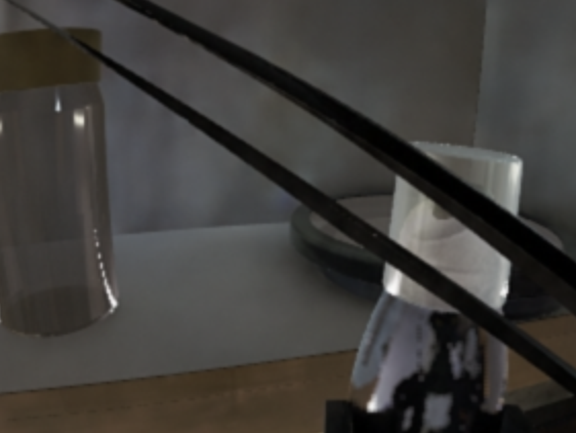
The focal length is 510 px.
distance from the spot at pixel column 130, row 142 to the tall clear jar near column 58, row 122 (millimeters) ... 242
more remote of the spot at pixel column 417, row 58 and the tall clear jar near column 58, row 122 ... spot at pixel column 417, row 58
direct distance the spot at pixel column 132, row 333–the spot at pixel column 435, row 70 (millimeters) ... 486
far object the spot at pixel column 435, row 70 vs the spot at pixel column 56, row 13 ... spot at pixel column 435, row 70
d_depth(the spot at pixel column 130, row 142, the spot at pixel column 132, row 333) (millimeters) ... 198
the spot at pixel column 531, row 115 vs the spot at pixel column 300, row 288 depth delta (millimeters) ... 123
